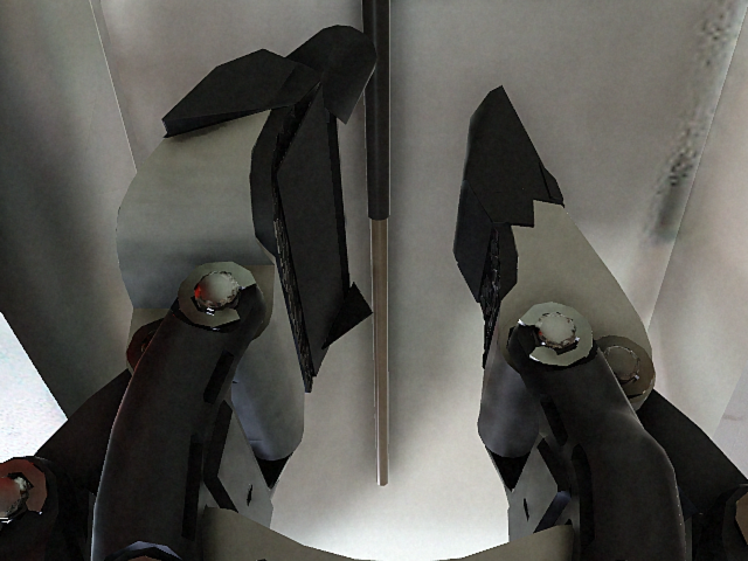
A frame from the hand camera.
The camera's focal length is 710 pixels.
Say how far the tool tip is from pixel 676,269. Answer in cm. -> 8.6
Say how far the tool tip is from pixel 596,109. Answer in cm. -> 4.8
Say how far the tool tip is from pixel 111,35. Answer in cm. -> 6.7
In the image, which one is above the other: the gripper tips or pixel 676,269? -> the gripper tips
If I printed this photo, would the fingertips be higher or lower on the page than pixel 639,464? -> higher
